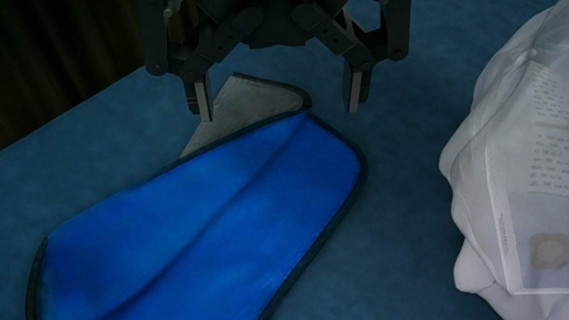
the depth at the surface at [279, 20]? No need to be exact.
The surface at [279, 20] sits about 29 cm away.
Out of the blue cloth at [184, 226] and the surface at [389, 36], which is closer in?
The surface at [389, 36] is closest.
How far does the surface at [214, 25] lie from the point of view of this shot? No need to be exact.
Roughly 31 cm.
